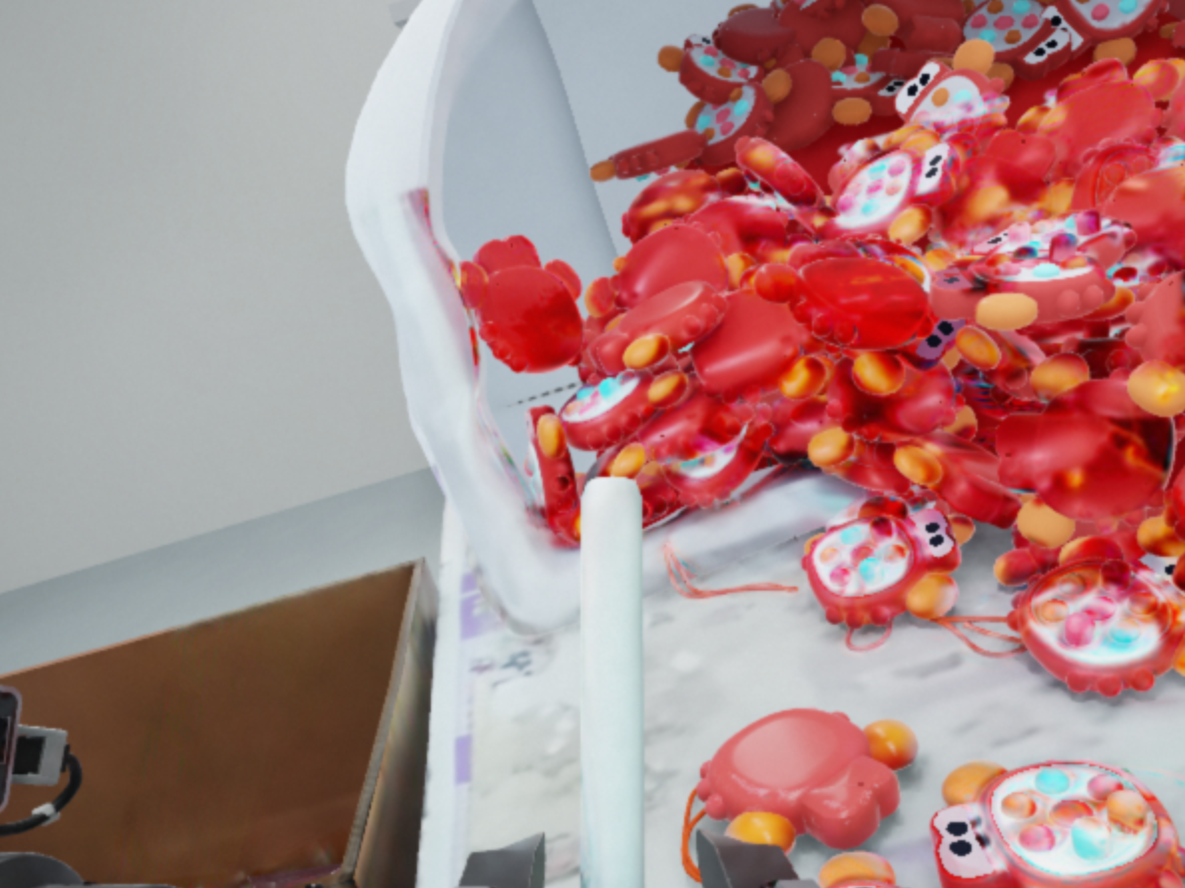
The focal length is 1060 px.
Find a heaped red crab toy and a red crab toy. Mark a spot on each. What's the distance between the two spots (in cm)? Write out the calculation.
Heaped red crab toy: pixel (1126, 473), depth ≈ 59.9 cm
Red crab toy: pixel (1108, 645), depth ≈ 54.6 cm
Difference in the image plane ≈ 10.2 cm
Depth difference = 59.9 - 54.6 = 5.3 cm
Total distance = √(difference in the image plane² + depth difference²) = √(10.2² + 5.3²) = 11.5 cm
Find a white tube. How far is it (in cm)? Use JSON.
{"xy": [619, 771], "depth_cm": 25.0}
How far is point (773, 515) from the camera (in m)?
0.789
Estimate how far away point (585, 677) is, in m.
0.257
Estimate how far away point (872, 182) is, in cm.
81.1
